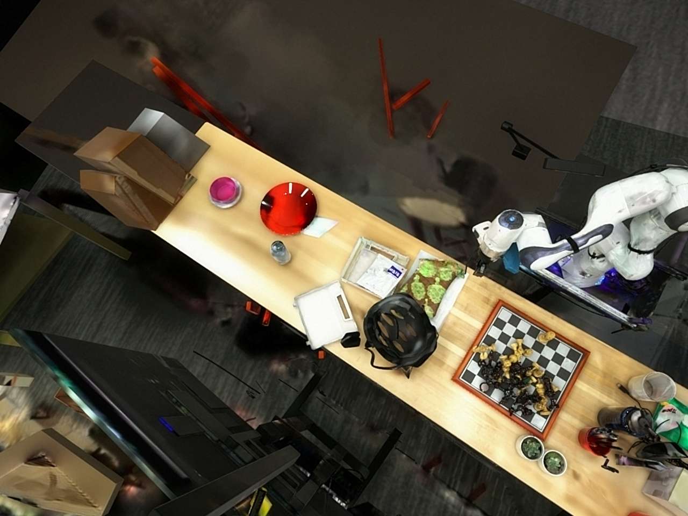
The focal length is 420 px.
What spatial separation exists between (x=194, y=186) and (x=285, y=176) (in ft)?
1.428

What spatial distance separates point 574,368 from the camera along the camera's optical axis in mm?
1570

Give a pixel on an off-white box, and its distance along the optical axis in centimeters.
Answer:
(350, 264), 180.2 centimeters

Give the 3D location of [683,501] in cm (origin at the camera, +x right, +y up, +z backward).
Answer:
(103.4, -74.2, -129.4)

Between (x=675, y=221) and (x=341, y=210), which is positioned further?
(x=341, y=210)

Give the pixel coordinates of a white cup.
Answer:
(637, 388)

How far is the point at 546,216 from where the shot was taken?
191.5 cm

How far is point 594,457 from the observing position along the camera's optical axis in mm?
1489

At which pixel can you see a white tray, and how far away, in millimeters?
(324, 326), 1727 millimeters

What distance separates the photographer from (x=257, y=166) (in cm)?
200.7

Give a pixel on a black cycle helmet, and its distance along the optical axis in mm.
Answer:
[413, 354], 1553 mm

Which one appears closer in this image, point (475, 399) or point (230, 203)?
point (475, 399)

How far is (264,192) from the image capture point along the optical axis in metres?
1.959

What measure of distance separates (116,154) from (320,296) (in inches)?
36.95

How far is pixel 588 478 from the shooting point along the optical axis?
146.9 cm

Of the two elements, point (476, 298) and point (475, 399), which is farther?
point (476, 298)

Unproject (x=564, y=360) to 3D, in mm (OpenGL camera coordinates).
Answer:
(820, -381, -1582)

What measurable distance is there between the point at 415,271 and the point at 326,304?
0.391m

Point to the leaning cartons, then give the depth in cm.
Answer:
(106,190), 163.4 cm

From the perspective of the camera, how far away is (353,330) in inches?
66.80

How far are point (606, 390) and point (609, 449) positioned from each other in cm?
21.6

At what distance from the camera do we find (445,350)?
1654mm
